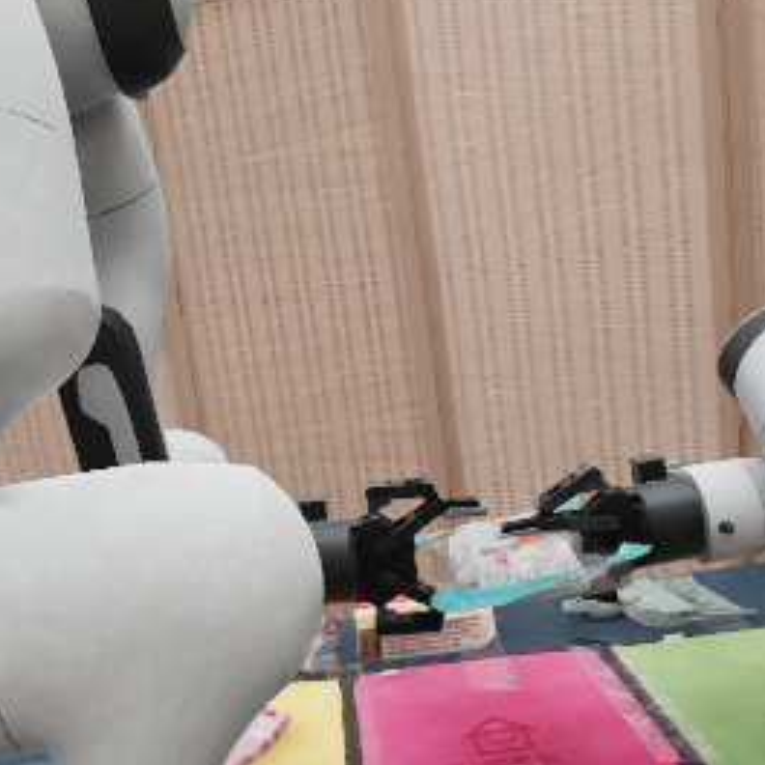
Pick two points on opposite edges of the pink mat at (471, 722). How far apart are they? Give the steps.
True size ≈ 31.4 cm
Opposite edges: (345, 737), (654, 702)
Size in pixels = √((654 − 345)² + (737 − 702)²) = 311 px
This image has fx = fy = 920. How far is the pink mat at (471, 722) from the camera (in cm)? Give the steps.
Depth = focal length × true size / size in pixels = 920 × 31.4 / 311 = 92.9 cm
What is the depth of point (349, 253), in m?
1.627
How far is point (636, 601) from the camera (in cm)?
114.8
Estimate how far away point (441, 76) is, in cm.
151.9
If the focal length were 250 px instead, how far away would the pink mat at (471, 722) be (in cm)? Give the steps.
Depth = focal length × true size / size in pixels = 250 × 31.4 / 311 = 25.2 cm
